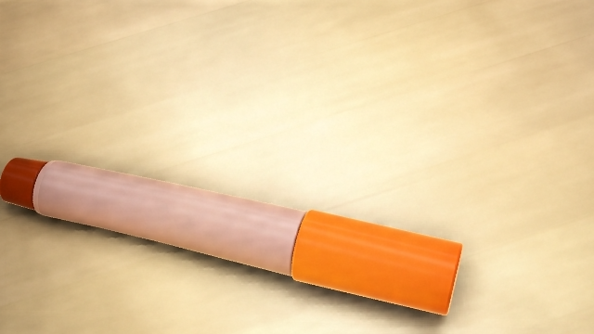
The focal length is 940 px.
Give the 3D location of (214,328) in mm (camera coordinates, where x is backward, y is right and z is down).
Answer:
(-246, -21, 42)

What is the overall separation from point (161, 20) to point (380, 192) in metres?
0.092

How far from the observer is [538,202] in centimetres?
25.8

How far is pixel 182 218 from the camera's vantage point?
0.247 metres

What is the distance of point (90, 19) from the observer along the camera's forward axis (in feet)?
0.982

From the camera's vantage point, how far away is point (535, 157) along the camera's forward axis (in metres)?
0.265

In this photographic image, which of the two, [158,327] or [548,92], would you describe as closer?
[158,327]

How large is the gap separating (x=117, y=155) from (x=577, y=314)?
0.135 metres

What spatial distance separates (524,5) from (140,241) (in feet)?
0.451

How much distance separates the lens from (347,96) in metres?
0.279

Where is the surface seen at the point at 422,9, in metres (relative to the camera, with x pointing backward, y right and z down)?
(-0.293, 0.039, -0.049)

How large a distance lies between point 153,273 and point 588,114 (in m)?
0.131

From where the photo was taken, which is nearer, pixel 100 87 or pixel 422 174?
pixel 422 174

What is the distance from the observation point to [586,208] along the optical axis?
256mm

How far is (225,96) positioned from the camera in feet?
0.923

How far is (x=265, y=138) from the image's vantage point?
0.273 meters

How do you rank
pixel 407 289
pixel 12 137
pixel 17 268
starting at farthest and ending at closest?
pixel 12 137
pixel 17 268
pixel 407 289
